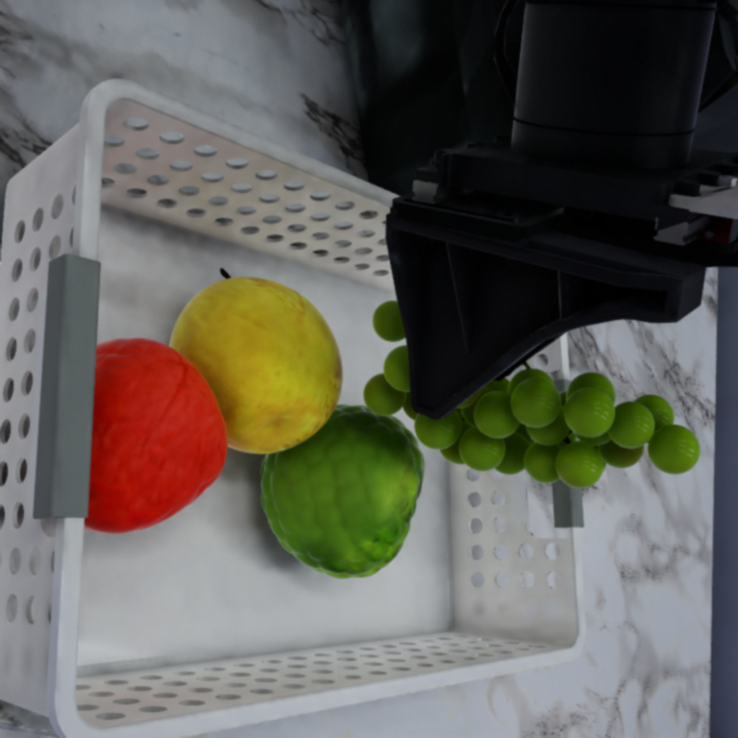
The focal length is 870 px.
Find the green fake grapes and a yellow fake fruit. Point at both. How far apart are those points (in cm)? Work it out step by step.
Green fake grapes: pixel (523, 415), depth ≈ 31.7 cm
Yellow fake fruit: pixel (294, 373), depth ≈ 33.2 cm
Offset in the image plane ≈ 8.6 cm
Depth offset = 33.2 − 31.7 = 1.5 cm
Total distance = √(offset in the image plane² + depth offset²) = √(8.6² + 1.5²) = 8.7 cm
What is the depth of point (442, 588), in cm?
48.9
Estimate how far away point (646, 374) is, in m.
0.736
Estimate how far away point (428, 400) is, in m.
0.328
